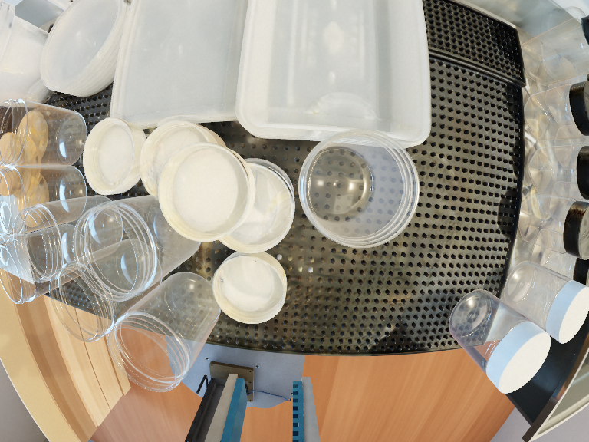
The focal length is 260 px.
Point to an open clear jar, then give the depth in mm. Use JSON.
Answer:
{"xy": [334, 179], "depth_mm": 205}

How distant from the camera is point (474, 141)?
7.93 inches

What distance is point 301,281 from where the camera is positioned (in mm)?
230

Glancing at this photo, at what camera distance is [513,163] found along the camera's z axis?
201 millimetres

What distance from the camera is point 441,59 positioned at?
189 millimetres

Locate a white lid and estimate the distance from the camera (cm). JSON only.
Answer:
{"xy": [246, 291], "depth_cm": 22.3}

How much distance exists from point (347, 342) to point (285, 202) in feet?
0.51

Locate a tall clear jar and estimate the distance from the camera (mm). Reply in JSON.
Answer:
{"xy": [167, 350], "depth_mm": 132}

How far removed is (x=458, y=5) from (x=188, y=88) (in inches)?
11.39

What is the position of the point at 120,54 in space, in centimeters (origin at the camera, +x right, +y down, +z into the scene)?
(-14.8, -14.2, 15.8)

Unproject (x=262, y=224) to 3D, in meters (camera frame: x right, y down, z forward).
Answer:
(-0.023, 0.003, 0.192)

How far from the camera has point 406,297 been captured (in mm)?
231

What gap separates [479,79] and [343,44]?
0.15m

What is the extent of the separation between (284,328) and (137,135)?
21.4 cm

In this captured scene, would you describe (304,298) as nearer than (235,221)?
No

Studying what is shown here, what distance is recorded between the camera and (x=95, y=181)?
178mm

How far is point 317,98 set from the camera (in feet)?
0.59

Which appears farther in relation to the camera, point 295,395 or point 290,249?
point 290,249

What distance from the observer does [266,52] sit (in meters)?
0.17

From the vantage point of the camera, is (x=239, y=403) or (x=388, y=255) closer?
(x=239, y=403)
